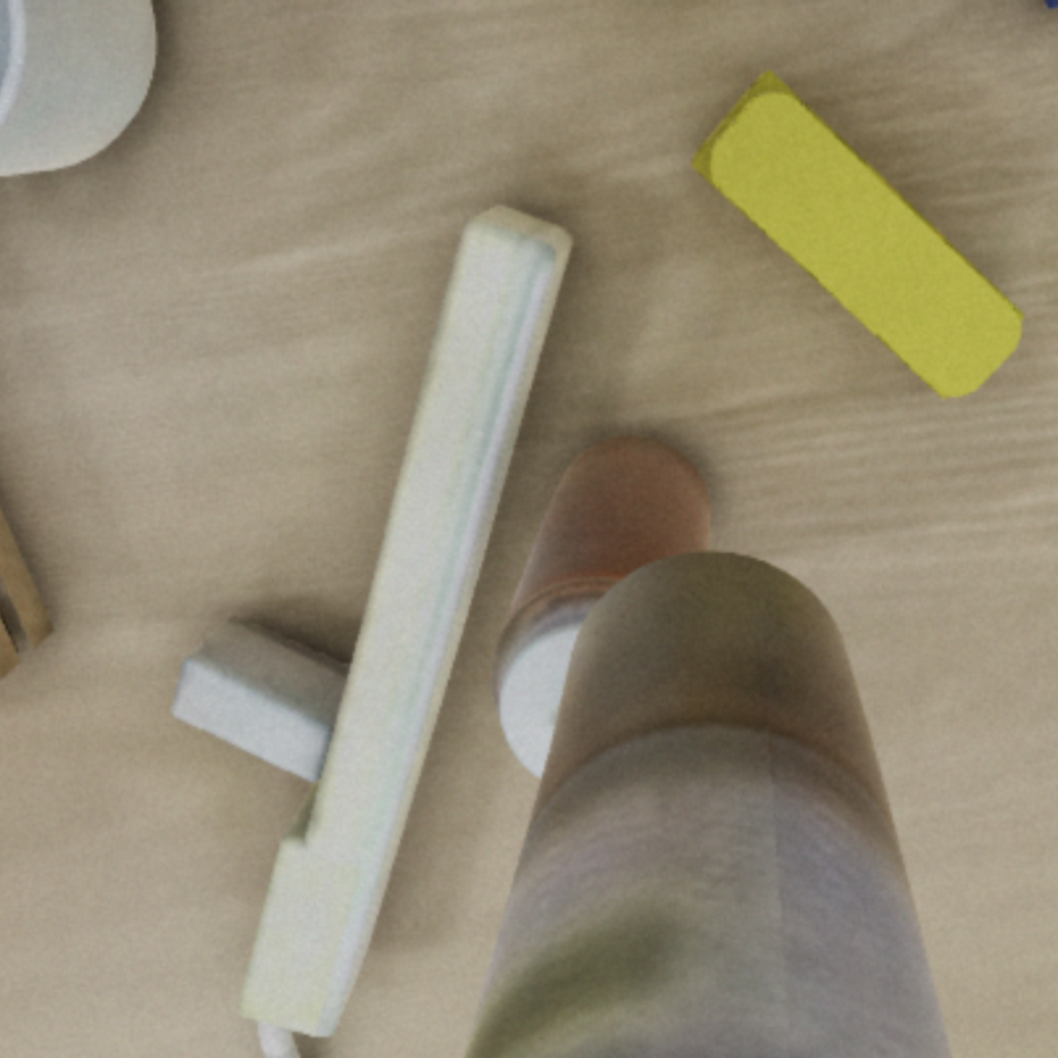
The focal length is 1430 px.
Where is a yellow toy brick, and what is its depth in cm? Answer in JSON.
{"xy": [951, 346], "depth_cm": 37.0}
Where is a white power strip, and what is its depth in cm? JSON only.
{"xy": [382, 688], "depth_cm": 41.6}
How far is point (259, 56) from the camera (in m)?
0.402
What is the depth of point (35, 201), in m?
0.417
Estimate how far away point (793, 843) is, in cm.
14.3
